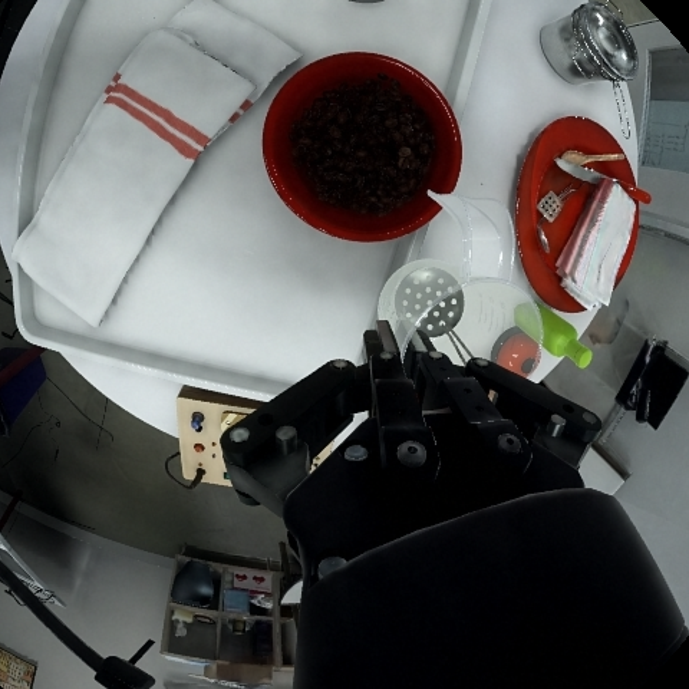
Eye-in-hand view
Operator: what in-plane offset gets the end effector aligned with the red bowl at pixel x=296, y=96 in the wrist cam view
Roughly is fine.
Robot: 0.06 m left, 0.16 m up
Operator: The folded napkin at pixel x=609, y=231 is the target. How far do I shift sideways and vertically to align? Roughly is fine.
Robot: 0.32 m right, 0.07 m up
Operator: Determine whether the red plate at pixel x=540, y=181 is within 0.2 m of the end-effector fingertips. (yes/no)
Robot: no
